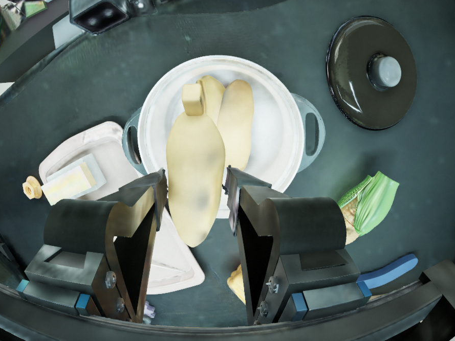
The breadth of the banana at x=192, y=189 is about 2.9 centimetres.
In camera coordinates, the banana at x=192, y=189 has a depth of 11.5 centimetres.
